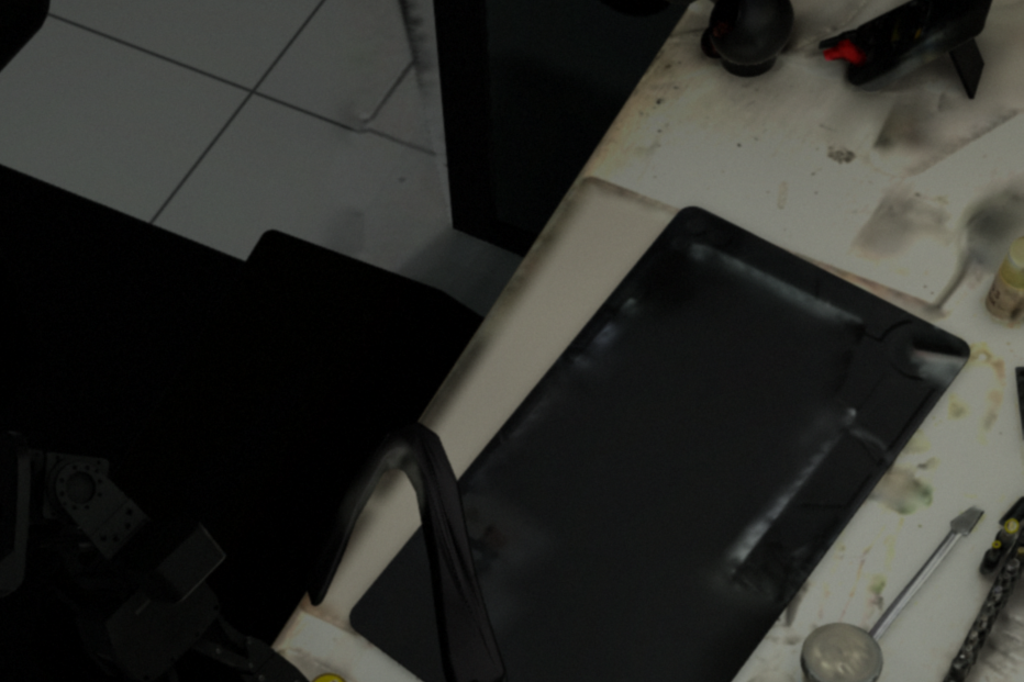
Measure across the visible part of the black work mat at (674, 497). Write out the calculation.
Actual size ≈ 26.5 cm
Endpoints: (530, 392), (799, 589)
Apparent size = √((799 − 530)² + (589 − 392)²) = 333 px
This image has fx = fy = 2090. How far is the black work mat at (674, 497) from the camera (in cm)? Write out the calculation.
Depth = focal length × actual size ÷ apparent size = 2090 × 26.5 ÷ 333 = 166.3 cm
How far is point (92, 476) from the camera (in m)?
1.336
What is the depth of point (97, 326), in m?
2.331
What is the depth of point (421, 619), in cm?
155.1
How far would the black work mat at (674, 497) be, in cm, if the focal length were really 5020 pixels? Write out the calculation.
Depth = focal length × actual size ÷ apparent size = 5020 × 26.5 ÷ 333 = 399.5 cm
